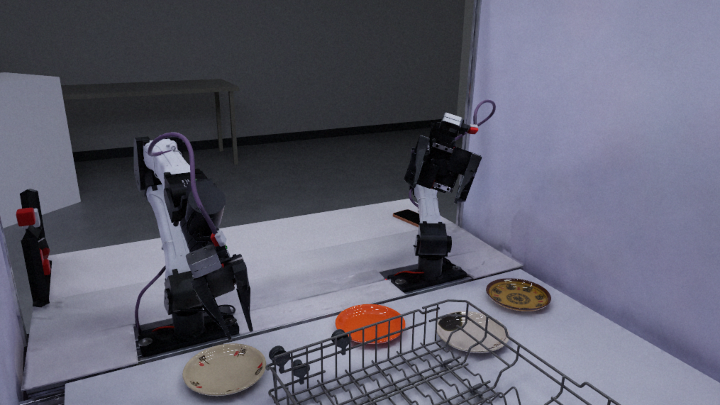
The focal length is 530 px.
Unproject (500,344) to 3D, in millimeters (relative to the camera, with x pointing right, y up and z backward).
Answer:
(289, -291, -1091)

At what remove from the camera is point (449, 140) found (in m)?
1.181

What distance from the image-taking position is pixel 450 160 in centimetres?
111.0

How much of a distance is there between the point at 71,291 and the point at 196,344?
412 mm

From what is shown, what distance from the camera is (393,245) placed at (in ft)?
5.180

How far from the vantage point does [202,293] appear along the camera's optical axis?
31.84 inches

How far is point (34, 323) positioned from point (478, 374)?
0.943 meters

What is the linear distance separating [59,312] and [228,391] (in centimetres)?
51.1

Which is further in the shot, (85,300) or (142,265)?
(142,265)

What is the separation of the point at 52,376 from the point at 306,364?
18.99 inches

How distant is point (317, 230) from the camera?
1.672 metres

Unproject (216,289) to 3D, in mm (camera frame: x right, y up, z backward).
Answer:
(-234, -142, -866)

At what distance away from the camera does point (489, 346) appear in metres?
1.098

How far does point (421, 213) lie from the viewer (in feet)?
4.587

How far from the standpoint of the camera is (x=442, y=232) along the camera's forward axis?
131.4cm

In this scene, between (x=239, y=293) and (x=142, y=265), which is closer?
(x=239, y=293)

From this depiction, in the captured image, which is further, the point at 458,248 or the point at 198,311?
the point at 458,248
